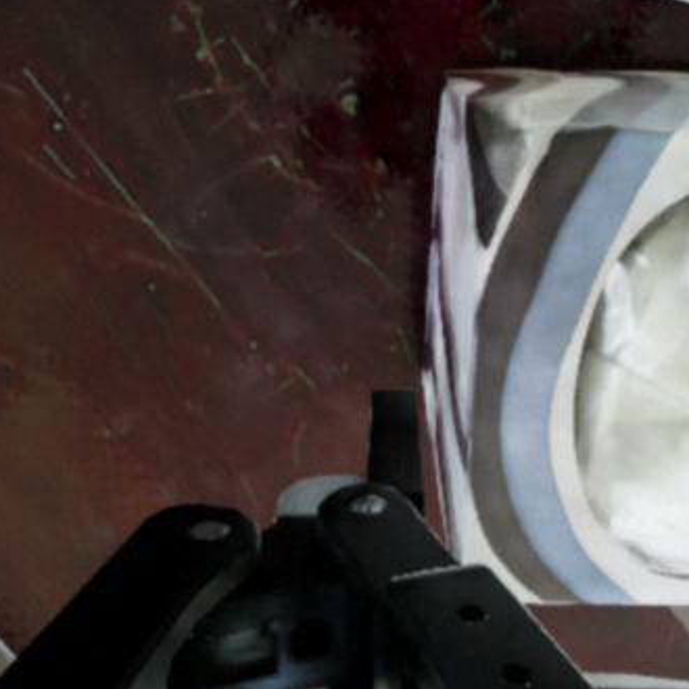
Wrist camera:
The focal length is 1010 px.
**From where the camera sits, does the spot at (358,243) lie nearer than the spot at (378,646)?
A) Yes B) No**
B)

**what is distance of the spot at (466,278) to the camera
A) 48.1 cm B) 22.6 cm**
B)

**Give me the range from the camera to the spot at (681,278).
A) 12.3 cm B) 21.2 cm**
B)

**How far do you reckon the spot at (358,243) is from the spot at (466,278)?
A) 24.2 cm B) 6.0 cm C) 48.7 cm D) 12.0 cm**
D)

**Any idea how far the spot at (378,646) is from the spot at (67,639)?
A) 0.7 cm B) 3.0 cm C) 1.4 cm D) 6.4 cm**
B)

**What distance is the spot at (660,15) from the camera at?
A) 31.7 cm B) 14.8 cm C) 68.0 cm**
A)

